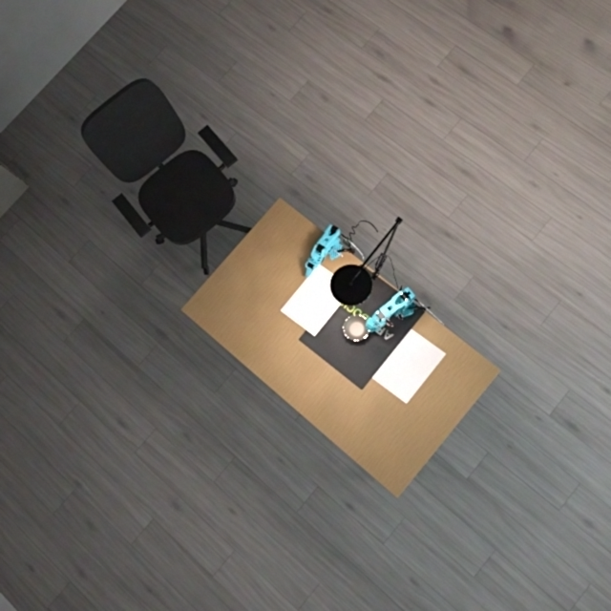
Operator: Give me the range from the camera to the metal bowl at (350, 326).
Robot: The camera sees the metal bowl at (350, 326) at a depth of 10.0 feet.
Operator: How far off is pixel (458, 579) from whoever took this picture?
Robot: Seen from the camera, pixel (458, 579) lies at a depth of 11.5 feet.
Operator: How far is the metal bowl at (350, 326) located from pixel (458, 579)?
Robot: The distance of the metal bowl at (350, 326) from pixel (458, 579) is about 5.1 feet.
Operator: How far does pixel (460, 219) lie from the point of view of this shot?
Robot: Pixel (460, 219) appears at a camera distance of 12.9 feet.
